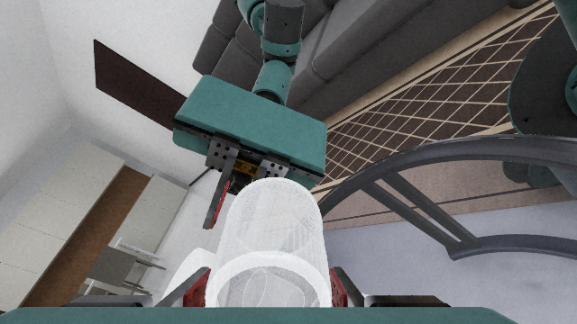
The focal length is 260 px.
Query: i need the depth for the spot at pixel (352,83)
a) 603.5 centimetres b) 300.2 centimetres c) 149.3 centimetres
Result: c) 149.3 centimetres
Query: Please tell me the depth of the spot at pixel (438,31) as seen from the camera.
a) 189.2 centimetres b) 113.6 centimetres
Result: b) 113.6 centimetres
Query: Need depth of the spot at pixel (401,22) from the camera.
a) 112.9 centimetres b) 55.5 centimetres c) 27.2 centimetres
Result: a) 112.9 centimetres
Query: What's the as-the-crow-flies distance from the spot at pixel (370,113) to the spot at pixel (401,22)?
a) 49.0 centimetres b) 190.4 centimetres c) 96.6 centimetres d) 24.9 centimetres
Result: a) 49.0 centimetres
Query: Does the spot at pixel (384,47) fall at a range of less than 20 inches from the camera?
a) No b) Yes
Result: a) No
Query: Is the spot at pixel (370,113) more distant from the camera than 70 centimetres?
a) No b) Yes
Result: b) Yes
